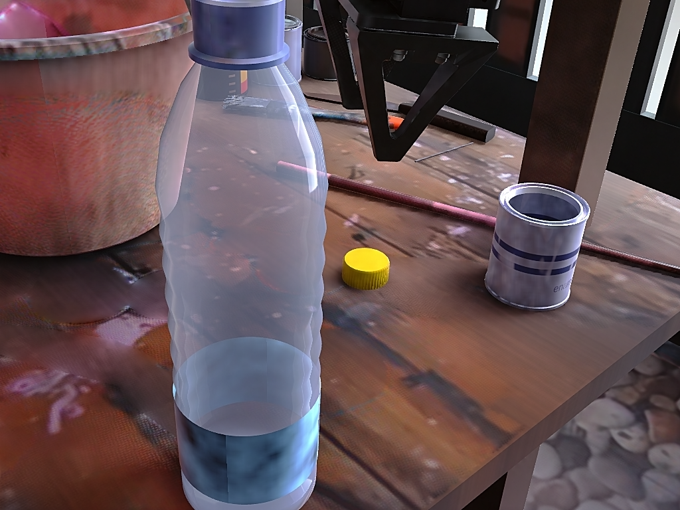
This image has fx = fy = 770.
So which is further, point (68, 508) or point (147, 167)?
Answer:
point (147, 167)
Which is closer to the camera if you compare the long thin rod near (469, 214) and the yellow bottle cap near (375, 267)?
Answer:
yellow bottle cap
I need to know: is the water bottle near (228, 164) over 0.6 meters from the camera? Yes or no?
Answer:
no
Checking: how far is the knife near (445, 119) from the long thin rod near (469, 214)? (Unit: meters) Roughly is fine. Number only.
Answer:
0.18
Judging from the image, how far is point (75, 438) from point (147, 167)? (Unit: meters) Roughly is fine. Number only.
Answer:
0.20
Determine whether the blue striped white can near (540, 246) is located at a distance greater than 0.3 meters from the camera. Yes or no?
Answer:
yes
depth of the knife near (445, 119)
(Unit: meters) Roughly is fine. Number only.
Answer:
0.73
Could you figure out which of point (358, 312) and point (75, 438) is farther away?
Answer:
point (358, 312)
